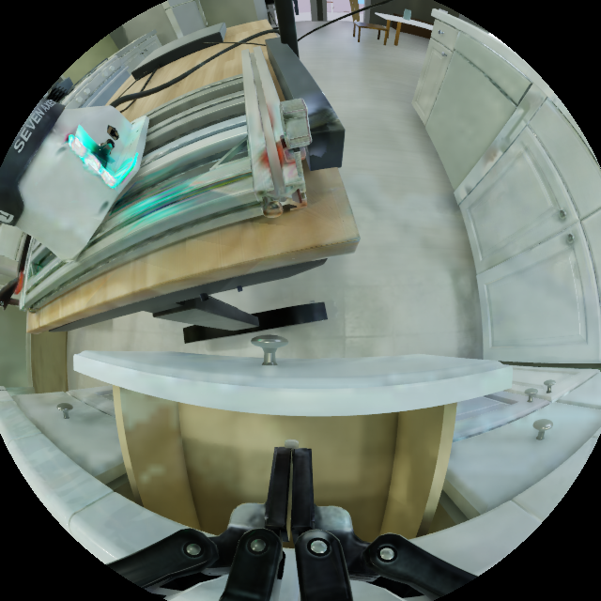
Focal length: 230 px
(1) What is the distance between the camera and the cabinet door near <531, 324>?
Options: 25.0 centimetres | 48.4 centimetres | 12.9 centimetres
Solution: 48.4 centimetres
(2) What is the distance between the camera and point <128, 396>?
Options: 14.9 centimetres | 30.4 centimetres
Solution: 14.9 centimetres
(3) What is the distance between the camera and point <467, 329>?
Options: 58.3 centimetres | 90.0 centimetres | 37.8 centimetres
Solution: 90.0 centimetres
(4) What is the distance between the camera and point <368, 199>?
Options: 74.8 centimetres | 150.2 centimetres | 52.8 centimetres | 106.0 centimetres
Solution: 106.0 centimetres
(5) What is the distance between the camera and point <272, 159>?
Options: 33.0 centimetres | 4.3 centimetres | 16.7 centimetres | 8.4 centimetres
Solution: 16.7 centimetres
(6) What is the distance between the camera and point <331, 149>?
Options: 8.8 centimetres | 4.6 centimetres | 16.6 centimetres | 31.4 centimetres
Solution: 16.6 centimetres
